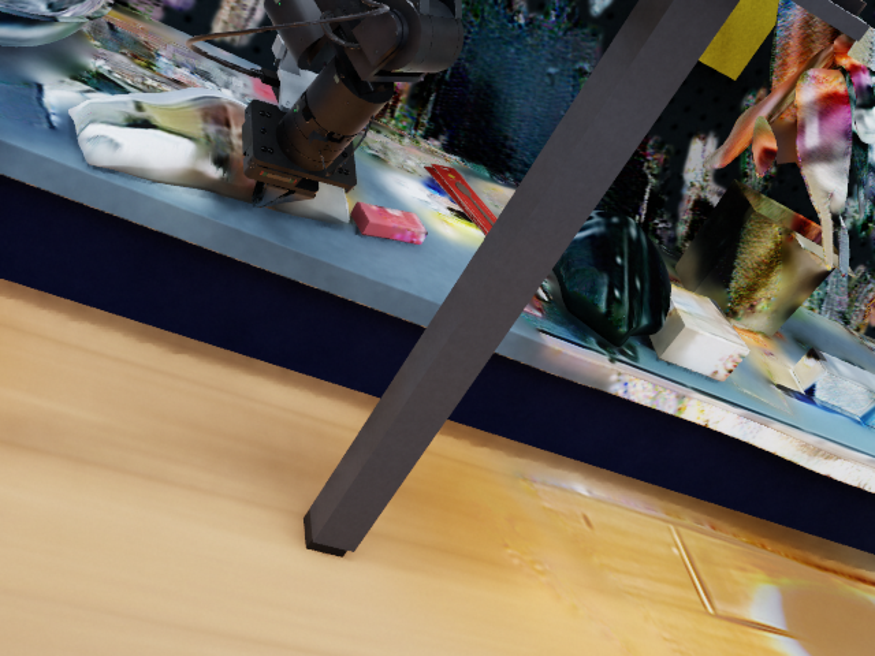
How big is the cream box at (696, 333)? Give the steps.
Actual size ≈ 10.9 cm
Opposite edges: (664, 321), (748, 352)
Apparent size = √((748 - 664)² + (352 - 321)²) = 90 px
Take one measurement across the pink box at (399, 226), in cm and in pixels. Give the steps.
Actual size ≈ 8.6 cm
Opposite edges: (351, 216), (427, 232)
Apparent size = √((427 - 351)² + (232 - 216)²) = 78 px
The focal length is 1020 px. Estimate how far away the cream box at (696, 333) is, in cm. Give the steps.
Distance = focal length × actual size / apparent size = 1020 × 10.9 / 90 = 123.5 cm
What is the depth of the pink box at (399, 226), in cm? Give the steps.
Distance = focal length × actual size / apparent size = 1020 × 8.6 / 78 = 112.5 cm
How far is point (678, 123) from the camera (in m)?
1.447
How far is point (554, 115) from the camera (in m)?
1.406
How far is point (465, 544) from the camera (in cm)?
105.7
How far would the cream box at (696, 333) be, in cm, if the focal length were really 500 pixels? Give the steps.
Distance = focal length × actual size / apparent size = 500 × 10.9 / 90 = 60.6 cm
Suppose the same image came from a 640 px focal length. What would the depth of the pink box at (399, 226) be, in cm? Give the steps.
Distance = focal length × actual size / apparent size = 640 × 8.6 / 78 = 70.6 cm
